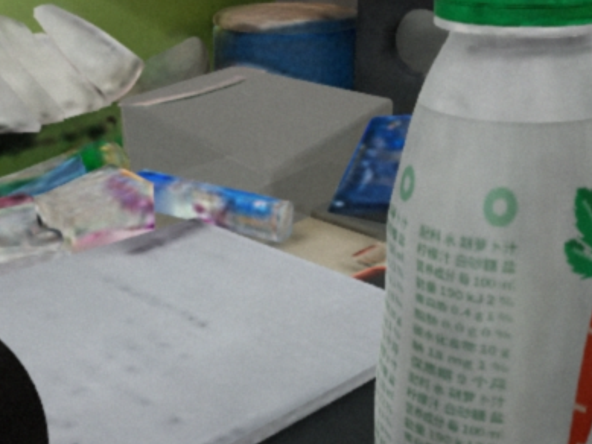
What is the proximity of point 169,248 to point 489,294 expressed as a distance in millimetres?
350

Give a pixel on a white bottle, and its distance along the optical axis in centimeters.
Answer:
[471,283], 20.5 centimeters

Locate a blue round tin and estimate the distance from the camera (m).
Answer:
(303, 20), 0.725 m

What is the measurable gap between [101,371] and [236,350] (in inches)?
2.42

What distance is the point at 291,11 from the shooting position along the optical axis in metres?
0.76

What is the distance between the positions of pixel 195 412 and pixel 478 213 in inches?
7.97

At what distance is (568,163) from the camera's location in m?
0.20

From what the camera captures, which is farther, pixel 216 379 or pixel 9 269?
pixel 9 269

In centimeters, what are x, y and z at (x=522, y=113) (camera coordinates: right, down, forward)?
(4.7, -2.3, 19.7)

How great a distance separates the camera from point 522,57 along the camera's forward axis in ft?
0.65

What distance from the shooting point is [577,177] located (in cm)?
19.9

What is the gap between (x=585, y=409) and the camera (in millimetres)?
215

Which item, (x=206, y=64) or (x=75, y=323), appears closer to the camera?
(x=75, y=323)

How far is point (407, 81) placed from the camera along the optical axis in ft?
2.25

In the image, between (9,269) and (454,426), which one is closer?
(454,426)

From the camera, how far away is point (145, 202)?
570mm

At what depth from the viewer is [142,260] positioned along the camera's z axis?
0.52 m

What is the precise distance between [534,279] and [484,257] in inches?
0.46

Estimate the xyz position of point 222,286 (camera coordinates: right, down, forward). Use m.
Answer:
(-0.038, 0.034, 0.486)
